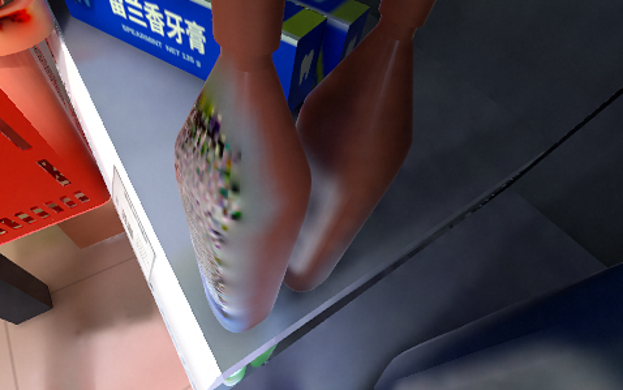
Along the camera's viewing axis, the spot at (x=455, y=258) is 0.217 m out.
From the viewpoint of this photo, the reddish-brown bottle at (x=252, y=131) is 0.041 m away.
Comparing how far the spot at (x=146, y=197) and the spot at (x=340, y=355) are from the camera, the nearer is the spot at (x=146, y=197).
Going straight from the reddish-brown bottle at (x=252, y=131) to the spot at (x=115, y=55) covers 0.218 m.
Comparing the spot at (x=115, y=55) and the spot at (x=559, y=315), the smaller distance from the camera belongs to the spot at (x=559, y=315).
